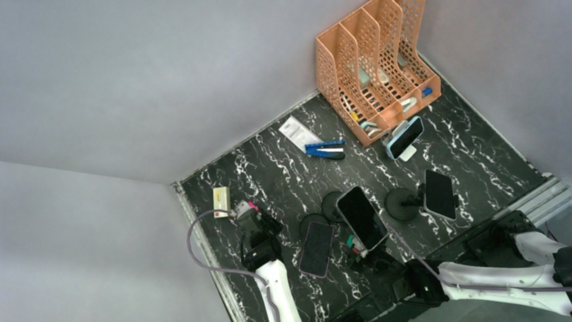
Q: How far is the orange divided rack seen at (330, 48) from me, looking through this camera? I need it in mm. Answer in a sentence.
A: The distance from the camera to the orange divided rack seen at (330, 48) comes out to 743 mm.
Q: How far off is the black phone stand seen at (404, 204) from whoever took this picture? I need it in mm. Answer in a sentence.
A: From where the picture was taken, the black phone stand seen at (404, 204) is about 724 mm away.
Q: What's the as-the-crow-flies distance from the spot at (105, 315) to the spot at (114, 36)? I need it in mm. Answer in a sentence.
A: The distance from the spot at (105, 315) to the spot at (114, 36) is 542 mm.
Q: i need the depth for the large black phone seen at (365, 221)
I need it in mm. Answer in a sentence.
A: The photo places the large black phone seen at (365, 221) at a depth of 510 mm.
